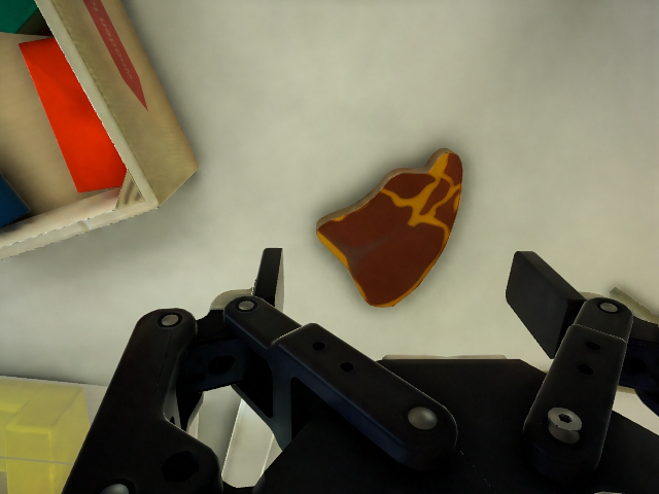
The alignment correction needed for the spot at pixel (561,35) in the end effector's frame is 0.086 metres to the right and 0.082 metres up.
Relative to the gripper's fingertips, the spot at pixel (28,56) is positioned 0.140 metres to the left, 0.074 metres up and 0.030 metres forward.
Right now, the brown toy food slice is 0.056 metres from the gripper tips.
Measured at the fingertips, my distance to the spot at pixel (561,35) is 0.135 metres.
